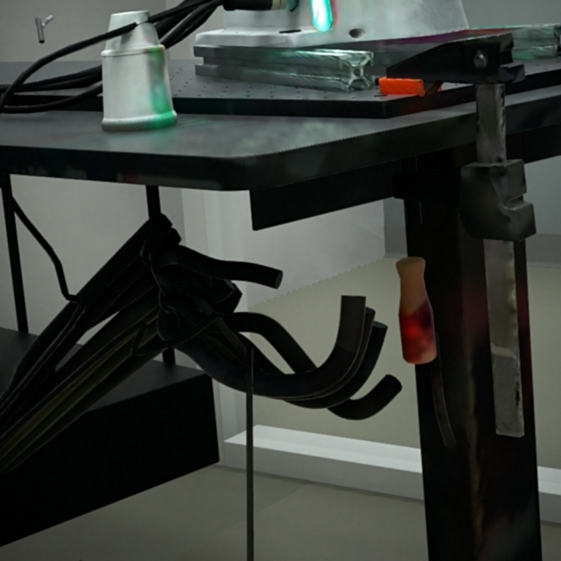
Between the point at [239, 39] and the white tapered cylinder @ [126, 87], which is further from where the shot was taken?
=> The point at [239, 39]
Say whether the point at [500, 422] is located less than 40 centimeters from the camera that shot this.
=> No
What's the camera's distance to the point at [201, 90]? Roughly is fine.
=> Roughly 110 centimeters
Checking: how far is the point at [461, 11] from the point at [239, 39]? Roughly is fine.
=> Roughly 17 centimeters
